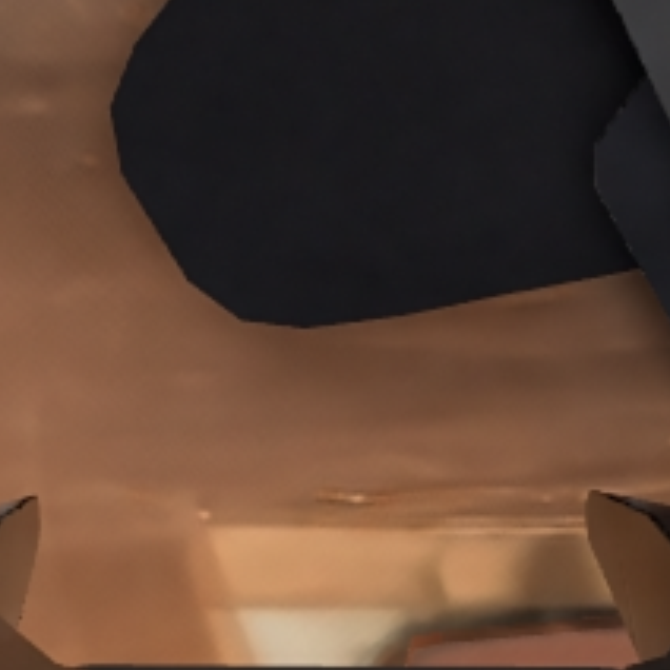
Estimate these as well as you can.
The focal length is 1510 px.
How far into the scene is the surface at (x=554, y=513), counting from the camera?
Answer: Close to 12.2 in.
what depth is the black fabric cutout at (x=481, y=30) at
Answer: 10.7 in.
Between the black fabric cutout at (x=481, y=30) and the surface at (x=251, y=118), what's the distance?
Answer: Somewhere around 1.8 in.
